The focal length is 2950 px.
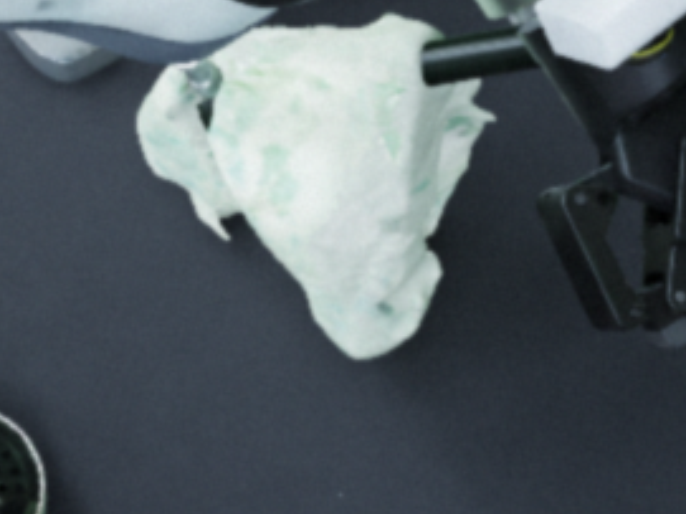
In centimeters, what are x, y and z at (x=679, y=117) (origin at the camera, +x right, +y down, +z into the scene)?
(12.8, -5.3, 111.7)

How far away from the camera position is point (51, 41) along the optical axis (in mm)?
1483

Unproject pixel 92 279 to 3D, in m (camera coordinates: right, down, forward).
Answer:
(-0.123, 0.011, 1.453)

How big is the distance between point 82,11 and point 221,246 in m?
0.402

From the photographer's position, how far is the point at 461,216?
1.466 metres

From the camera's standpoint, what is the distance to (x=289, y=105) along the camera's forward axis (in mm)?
1310

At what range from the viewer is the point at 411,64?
1.296 metres

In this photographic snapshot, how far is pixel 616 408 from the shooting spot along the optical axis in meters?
1.423

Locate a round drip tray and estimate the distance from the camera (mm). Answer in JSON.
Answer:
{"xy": [41, 512], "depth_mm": 1364}

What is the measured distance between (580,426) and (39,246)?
0.281m

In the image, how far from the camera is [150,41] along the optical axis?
1.091 m

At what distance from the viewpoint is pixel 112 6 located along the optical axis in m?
1.071

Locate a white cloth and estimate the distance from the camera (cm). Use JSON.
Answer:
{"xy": [340, 127], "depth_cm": 131.1}

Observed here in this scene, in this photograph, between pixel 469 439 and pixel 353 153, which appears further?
pixel 469 439

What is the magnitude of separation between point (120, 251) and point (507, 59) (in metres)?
0.263

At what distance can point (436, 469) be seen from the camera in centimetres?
141.1

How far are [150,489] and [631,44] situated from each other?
1.544 ft
